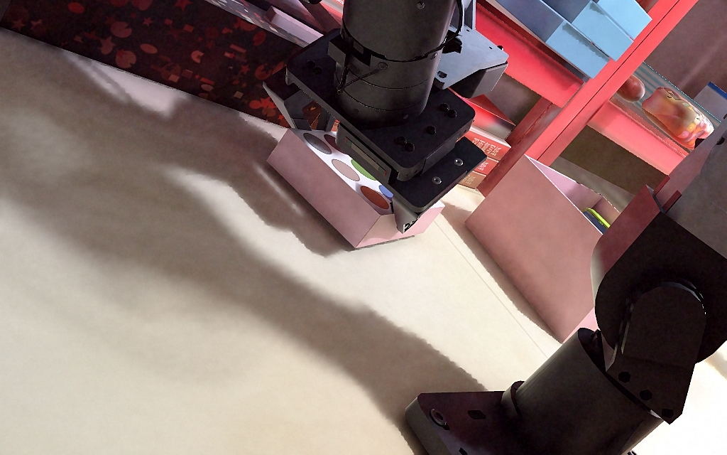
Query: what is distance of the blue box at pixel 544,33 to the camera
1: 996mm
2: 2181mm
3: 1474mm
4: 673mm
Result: 4: 673mm
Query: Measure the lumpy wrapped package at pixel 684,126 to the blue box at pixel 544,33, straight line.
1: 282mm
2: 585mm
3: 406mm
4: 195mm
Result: 3: 406mm
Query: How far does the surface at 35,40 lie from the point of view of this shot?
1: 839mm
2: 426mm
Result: 2: 426mm
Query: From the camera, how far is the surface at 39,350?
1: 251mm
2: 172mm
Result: 1: 251mm
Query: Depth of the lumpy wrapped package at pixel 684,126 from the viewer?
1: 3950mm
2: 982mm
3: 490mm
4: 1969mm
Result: 2: 982mm
